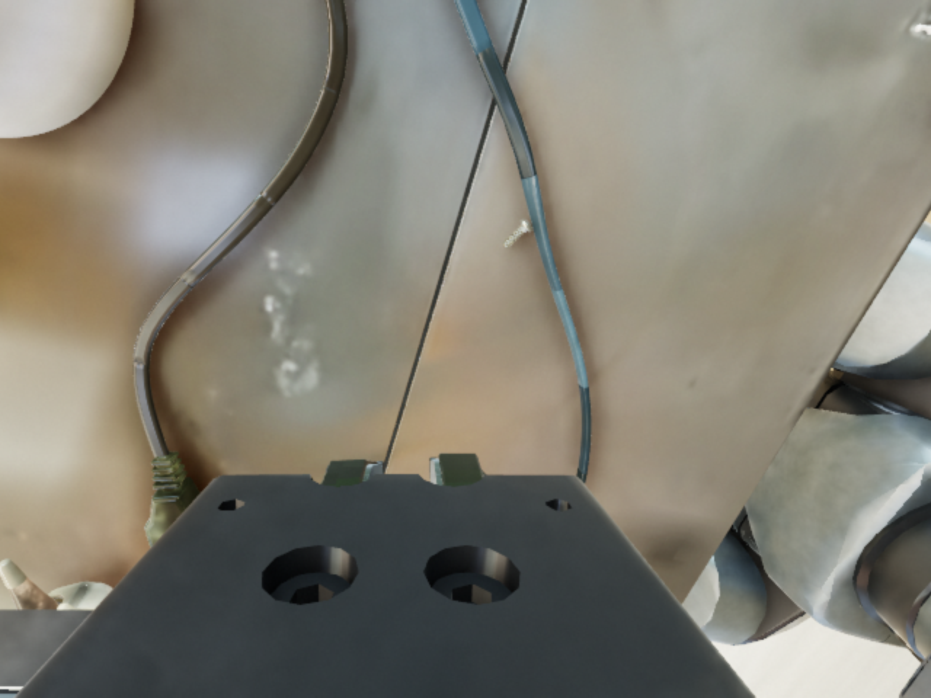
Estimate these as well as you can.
Input: How far away from the viewer does the blue-grey cord @ (x=489, y=55) sit, in inches? A rough figure will do.
Output: 5in
Input: How far away from the viewer does the spot at (x=88, y=103) sit, in inches? A rough figure will do.
Output: 5in
Input: How far away from the viewer does the spot at (x=794, y=500) sit, in inches? A rough figure will do.
Output: 12in
Input: How far away from the viewer does the spot at (x=925, y=596) sit, in inches? A rough figure will do.
Output: 9in
Input: How far laterally do the gripper fingers have to travel to be aligned with the blue-grey cord @ (x=489, y=55), in inches? A rough figure will do.
Output: 1in right
Input: The spot at (x=925, y=596) — how much sideways and how much up or down to line up, in inches? A rough figure will do.
Output: 10in right, then 4in down
Input: How far is the spot at (x=794, y=500) laterally from where the fingertips are, in inches? A rough figure will do.
Output: 9in right
